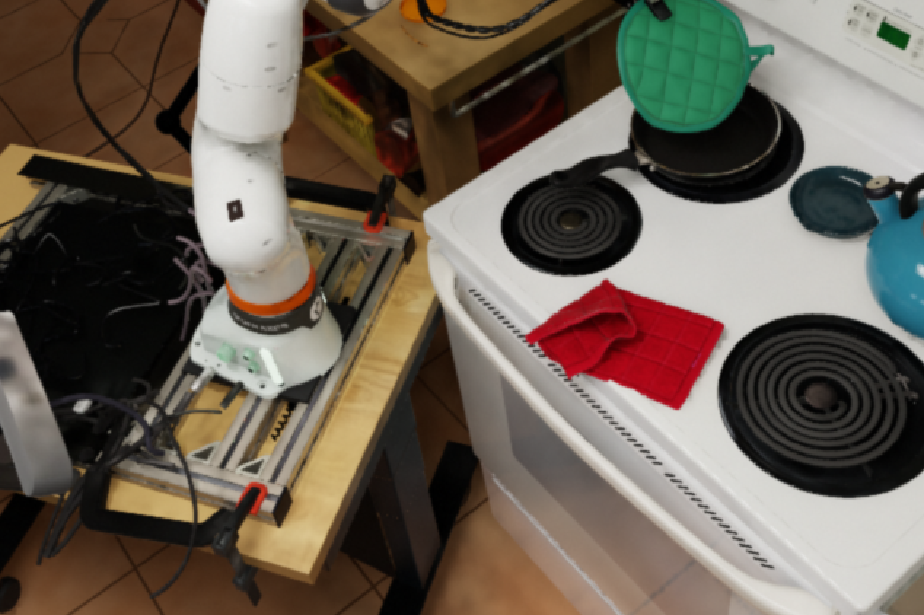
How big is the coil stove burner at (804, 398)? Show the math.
True size: about 18.5 cm
Opposite edges: (737, 398), (905, 398)
Size in pixels = 905 - 737 = 168 px
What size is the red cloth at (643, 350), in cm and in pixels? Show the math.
True size: about 18.9 cm
Opposite edges: (552, 316), (700, 371)
Size in pixels = sqrt((700 - 552)^2 + (371 - 316)^2) = 158 px
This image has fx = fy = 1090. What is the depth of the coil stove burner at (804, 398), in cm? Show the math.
Distance = focal length * true size / size in pixels = 1090 * 18.5 / 168 = 120.0 cm
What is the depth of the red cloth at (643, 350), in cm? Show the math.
Distance = focal length * true size / size in pixels = 1090 * 18.9 / 158 = 130.4 cm
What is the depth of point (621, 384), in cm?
131.2
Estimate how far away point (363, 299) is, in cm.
164.6
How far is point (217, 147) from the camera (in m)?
1.305
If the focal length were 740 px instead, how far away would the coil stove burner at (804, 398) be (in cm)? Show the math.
Distance = focal length * true size / size in pixels = 740 * 18.5 / 168 = 81.5 cm
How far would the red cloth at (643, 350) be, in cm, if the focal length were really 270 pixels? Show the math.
Distance = focal length * true size / size in pixels = 270 * 18.9 / 158 = 32.3 cm
